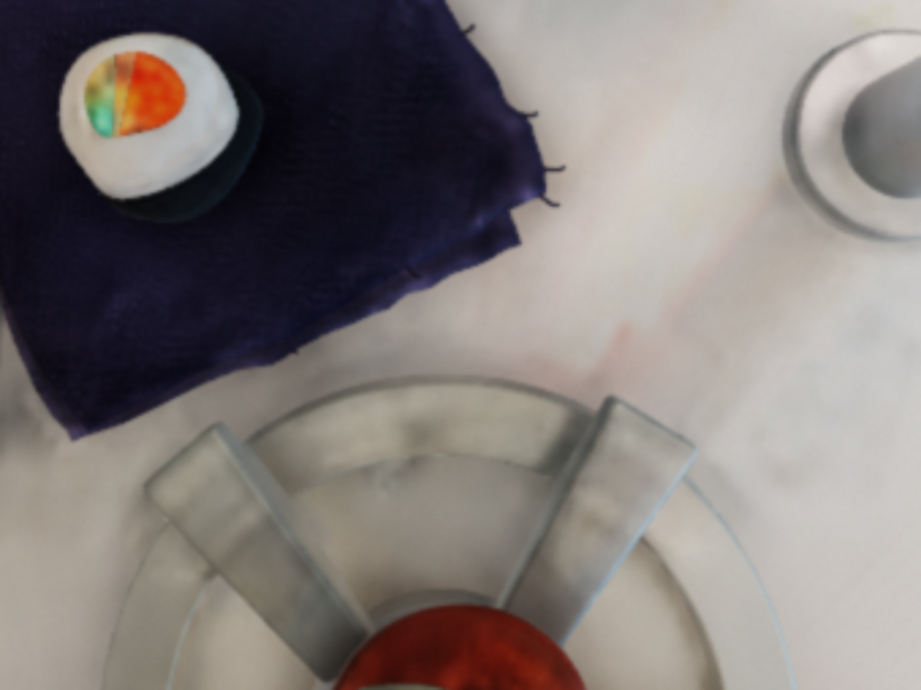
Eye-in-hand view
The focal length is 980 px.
50 mm: is the sushi roll wider than that? Yes or no? Answer: no
how far away is the sushi roll from the camera in this shot
Give it in mm. Answer: approximately 166 mm
